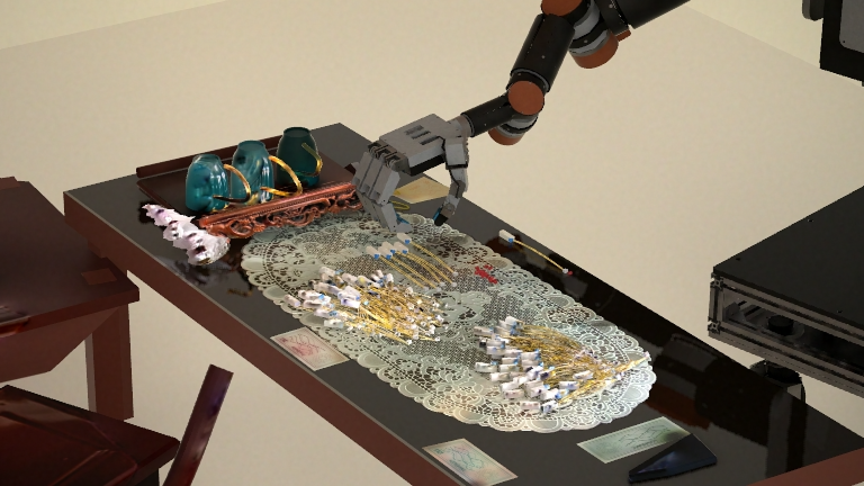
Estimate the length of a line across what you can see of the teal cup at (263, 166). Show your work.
Physical size ≈ 10.2 cm
Edge pixels: (256, 140), (273, 197)
Apparent size = √((273 − 256)² + (197 − 140)²) = 59 px
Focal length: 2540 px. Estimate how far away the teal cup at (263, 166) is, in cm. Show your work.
Distance from the camera = focal length × physical size / apparent size = 2540 × 10.2 / 59 = 439.1 cm
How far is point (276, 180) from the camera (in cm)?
445.7
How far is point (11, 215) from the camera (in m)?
4.66
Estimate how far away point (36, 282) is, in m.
4.41
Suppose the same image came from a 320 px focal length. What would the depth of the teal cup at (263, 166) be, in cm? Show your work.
Distance from the camera = focal length × physical size / apparent size = 320 × 10.2 / 59 = 55.3 cm
